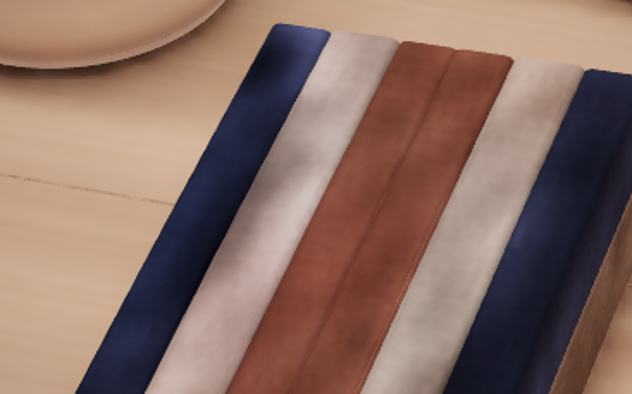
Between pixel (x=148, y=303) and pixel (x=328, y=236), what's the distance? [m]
0.028
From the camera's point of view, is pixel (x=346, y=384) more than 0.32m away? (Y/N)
Y.
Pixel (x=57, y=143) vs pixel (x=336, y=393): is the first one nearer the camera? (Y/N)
N.
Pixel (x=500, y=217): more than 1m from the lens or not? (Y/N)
N.
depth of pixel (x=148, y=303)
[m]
0.568
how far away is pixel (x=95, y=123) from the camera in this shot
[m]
0.651
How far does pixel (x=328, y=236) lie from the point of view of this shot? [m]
0.577
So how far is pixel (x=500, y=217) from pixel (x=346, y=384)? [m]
0.040
